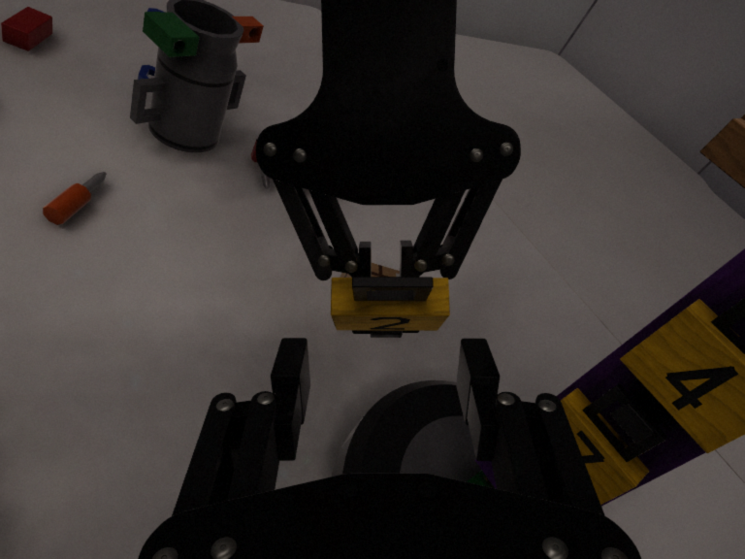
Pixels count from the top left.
the brick longest visible dimension (centimetres)	4
deeper object, the orange pointed cylinder vs the grey cylindrical container	grey cylindrical container
